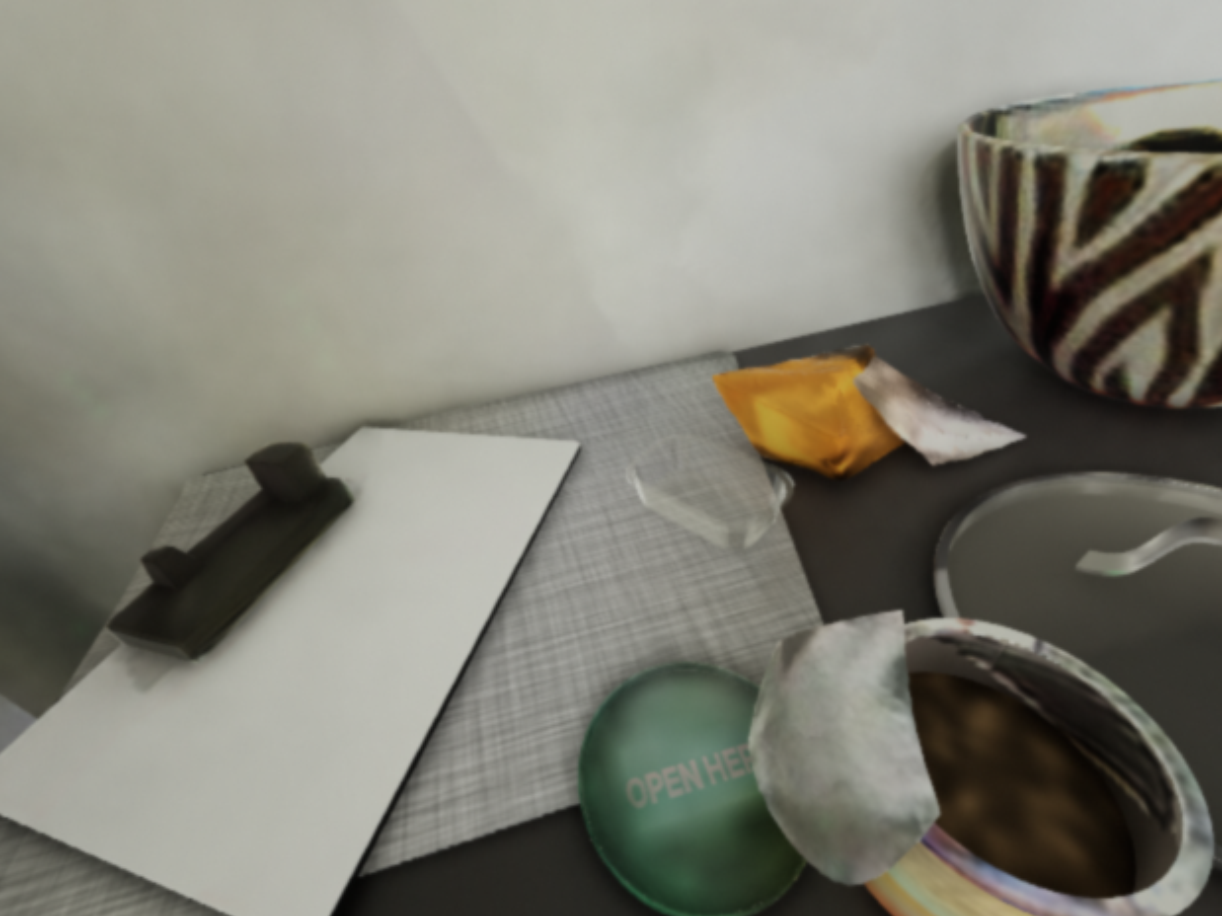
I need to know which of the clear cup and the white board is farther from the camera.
clear cup
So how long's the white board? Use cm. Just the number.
30.1
